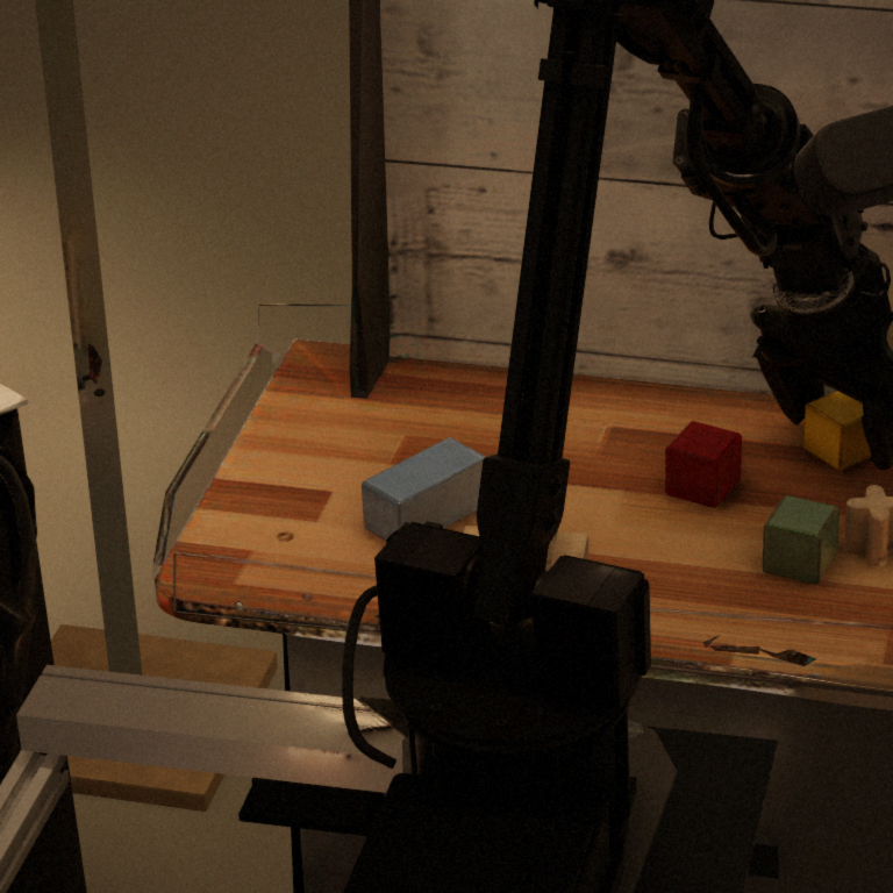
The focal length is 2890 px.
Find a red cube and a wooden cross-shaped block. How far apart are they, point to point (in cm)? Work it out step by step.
Red cube: pixel (712, 463), depth ≈ 144.8 cm
Wooden cross-shaped block: pixel (869, 538), depth ≈ 141.3 cm
Difference across the image ≈ 8.2 cm
Depth difference = 144.8 - 141.3 = 3.5 cm
Straight-line distance = √(difference across the image² + depth difference²) = √(8.2² + 3.5²) = 8.9 cm
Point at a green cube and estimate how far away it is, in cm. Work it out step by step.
Location: (788, 530)
Opposite edges: (792, 579), (809, 500)
Size in pixels = √((809 - 792)² + (579 - 500)²) = 81 px
Real size ≈ 4.0 cm
Distance from the camera = focal length × real size / size in pixels = 2890 × 4.0 / 81 = 142.7 cm
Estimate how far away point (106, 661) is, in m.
2.246
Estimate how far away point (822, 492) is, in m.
1.472
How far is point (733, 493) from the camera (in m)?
1.473
